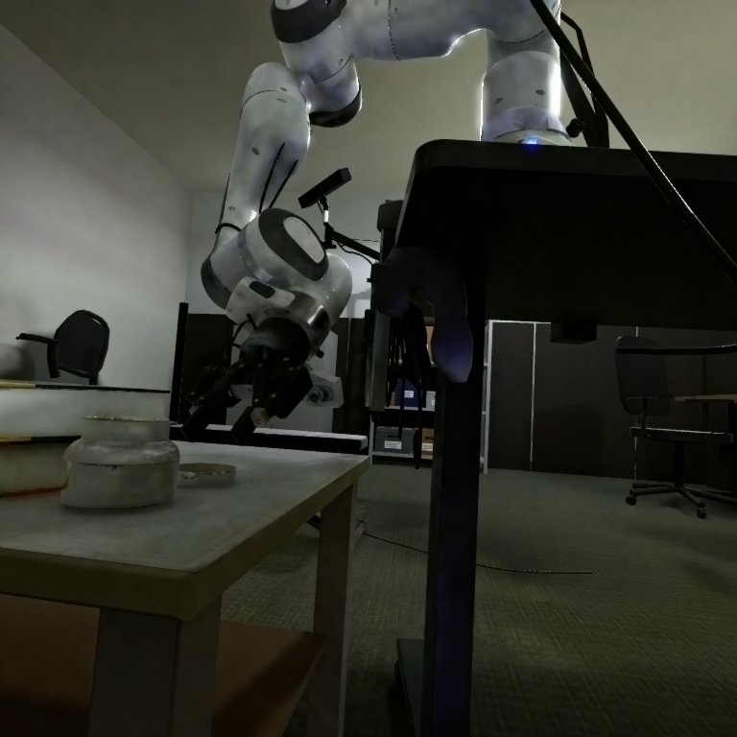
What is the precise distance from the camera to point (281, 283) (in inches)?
23.97

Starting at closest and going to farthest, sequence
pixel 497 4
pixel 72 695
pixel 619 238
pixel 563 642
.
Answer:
pixel 619 238 < pixel 72 695 < pixel 497 4 < pixel 563 642

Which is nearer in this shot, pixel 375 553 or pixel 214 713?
pixel 214 713

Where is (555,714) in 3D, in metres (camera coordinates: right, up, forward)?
(0.332, -0.616, 0.808)

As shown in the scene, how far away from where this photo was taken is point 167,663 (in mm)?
234

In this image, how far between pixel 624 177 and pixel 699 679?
1.108 metres

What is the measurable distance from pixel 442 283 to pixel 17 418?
40.8cm

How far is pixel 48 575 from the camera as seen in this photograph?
227mm

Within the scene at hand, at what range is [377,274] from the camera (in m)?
0.529

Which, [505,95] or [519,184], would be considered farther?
[505,95]

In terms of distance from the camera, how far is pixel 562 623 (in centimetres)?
116.4

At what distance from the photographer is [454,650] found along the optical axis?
0.579 metres

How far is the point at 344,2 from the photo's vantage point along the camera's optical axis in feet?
2.294

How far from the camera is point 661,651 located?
3.453 feet

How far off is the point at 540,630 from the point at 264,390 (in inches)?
40.98

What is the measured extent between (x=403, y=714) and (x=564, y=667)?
1.305ft

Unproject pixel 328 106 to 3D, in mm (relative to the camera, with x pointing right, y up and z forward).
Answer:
(-70, 459, 793)
